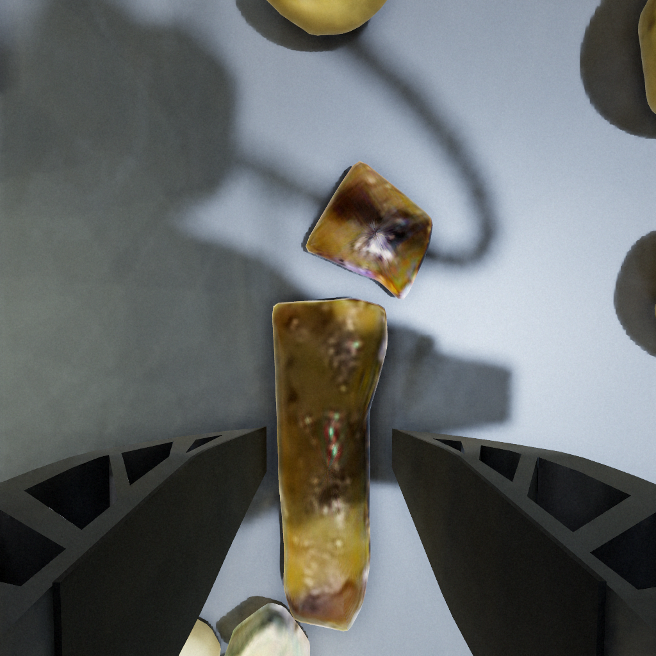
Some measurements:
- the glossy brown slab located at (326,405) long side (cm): 8.4
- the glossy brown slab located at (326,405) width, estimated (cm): 2.3
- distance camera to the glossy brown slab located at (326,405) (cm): 9.4
